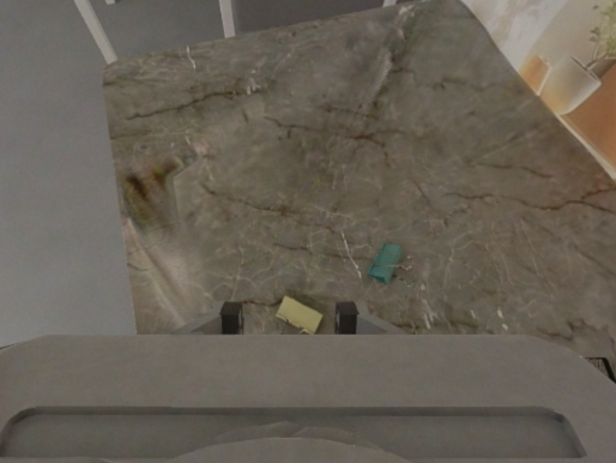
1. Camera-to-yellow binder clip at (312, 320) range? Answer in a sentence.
Relative to the camera, the yellow binder clip at (312, 320) sits at a depth of 0.414 meters.
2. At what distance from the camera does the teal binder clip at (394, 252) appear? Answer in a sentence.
Judging by eye, the teal binder clip at (394, 252) is 0.450 meters from the camera.
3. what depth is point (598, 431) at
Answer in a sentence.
The camera is separated from point (598, 431) by 0.092 meters.
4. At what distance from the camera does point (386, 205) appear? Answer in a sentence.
Point (386, 205) has a depth from the camera of 0.499 meters.
